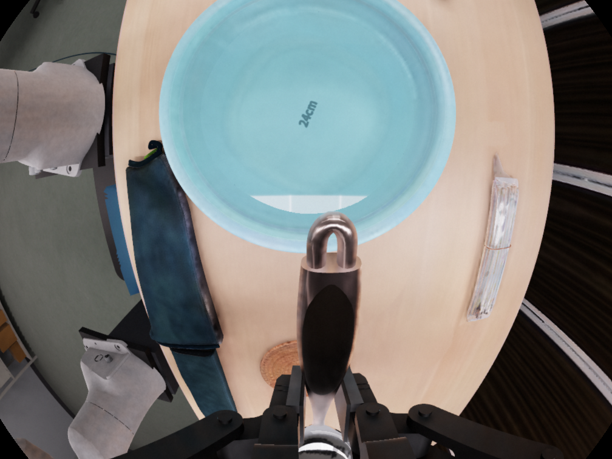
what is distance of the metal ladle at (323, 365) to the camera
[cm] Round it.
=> roughly 7 centimetres
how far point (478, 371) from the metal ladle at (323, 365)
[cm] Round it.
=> roughly 59 centimetres
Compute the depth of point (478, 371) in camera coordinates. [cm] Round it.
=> roughly 41 centimetres
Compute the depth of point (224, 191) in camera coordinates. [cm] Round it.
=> roughly 22 centimetres
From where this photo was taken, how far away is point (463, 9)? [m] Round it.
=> roughly 0.20 metres
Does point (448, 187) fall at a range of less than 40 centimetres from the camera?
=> yes
